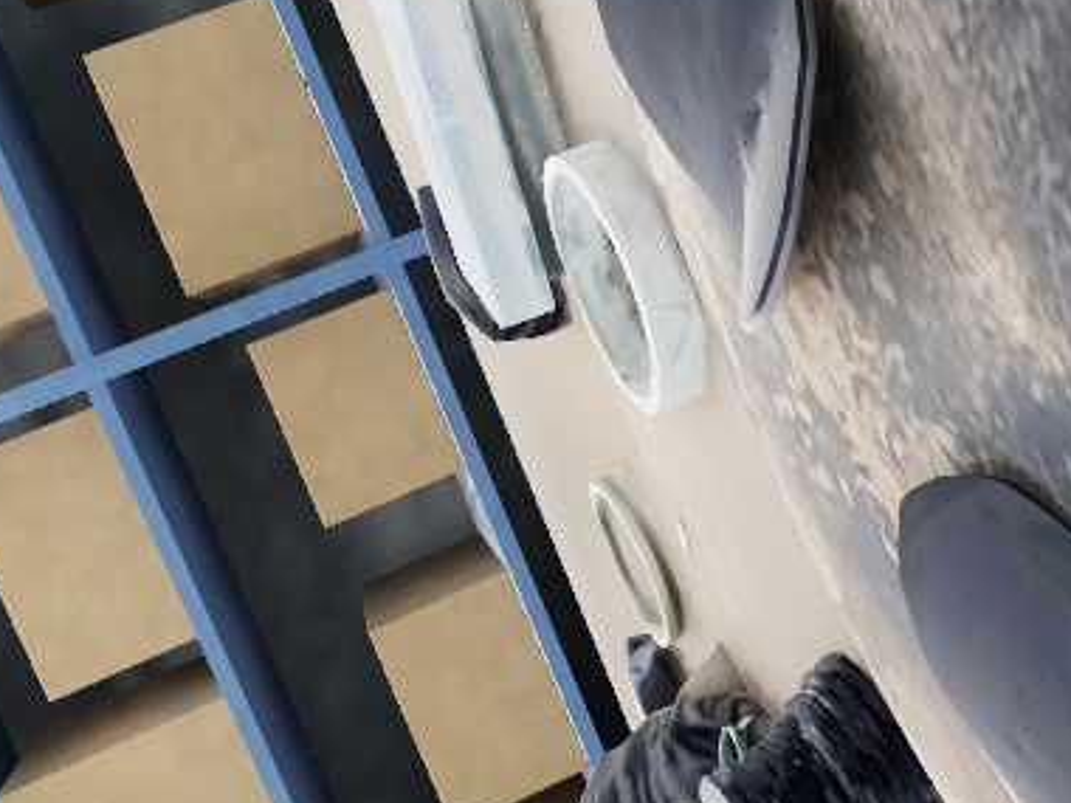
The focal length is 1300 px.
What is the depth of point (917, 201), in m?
0.203
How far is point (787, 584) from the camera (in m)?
0.427
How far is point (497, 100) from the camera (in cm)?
44.9
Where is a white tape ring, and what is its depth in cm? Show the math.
Position in the image: (598, 181)
Edges: (576, 146), (678, 402)
Span in the image = √((678 − 576)² + (402 − 146)²) = 276 px
Physical span ≈ 8.7 cm
Depth = focal length × physical span / span in the image = 1300 × 8.7 / 276 = 41.0 cm
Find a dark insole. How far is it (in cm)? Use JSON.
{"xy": [737, 69], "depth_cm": 23.9}
